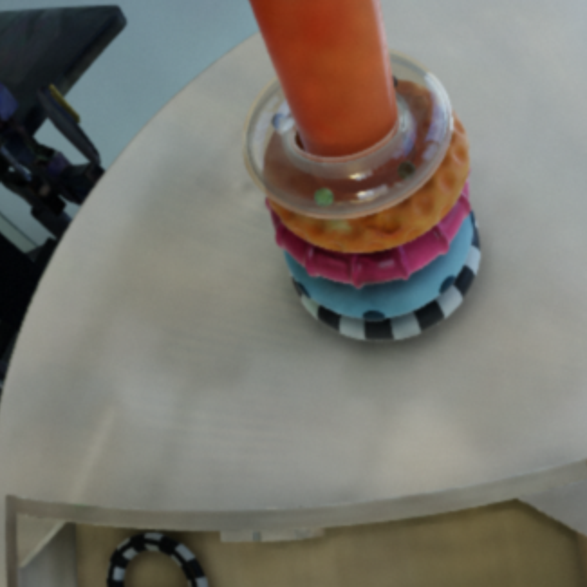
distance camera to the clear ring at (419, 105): 172 mm
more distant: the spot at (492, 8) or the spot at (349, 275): the spot at (492, 8)
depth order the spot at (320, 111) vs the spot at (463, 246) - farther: the spot at (463, 246)
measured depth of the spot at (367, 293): 230 mm
